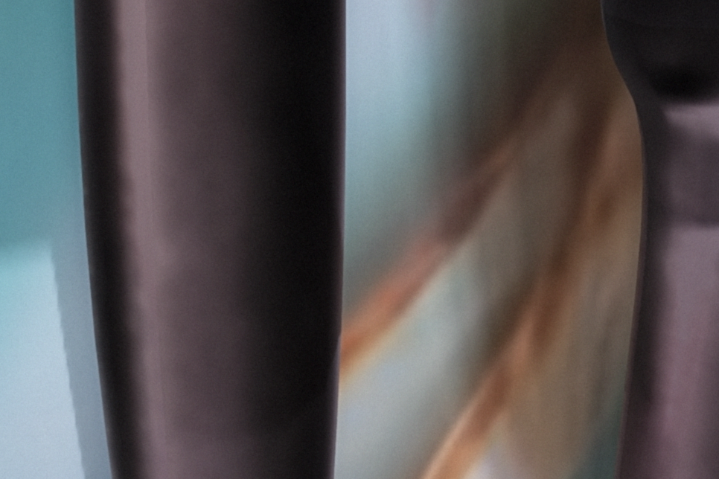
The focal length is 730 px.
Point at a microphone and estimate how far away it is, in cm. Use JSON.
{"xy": [249, 142], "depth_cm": 9.7}
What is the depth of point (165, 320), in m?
0.105
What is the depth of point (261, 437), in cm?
11.2
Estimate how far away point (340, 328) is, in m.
0.123
